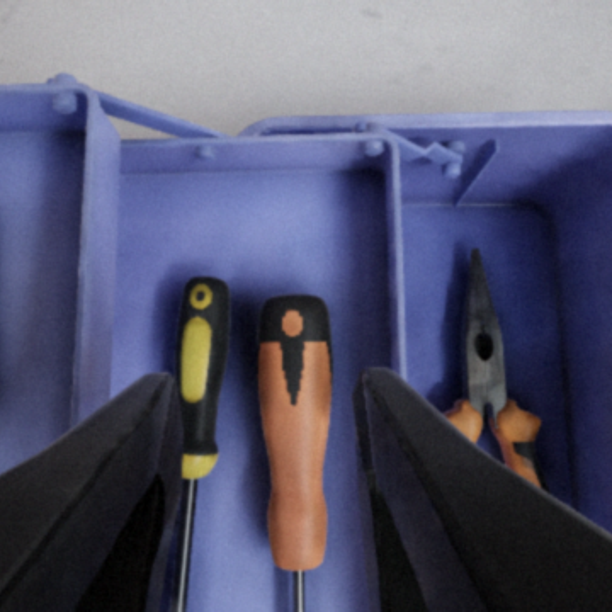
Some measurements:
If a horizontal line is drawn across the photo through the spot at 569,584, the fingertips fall above it.
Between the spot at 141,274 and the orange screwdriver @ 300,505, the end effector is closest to the orange screwdriver @ 300,505.
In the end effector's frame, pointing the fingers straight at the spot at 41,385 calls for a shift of 66 millimetres left and 35 millimetres down.
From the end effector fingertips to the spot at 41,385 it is 89 millimetres.
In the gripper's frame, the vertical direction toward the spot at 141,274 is down.
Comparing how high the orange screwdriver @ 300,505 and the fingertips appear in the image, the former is lower.
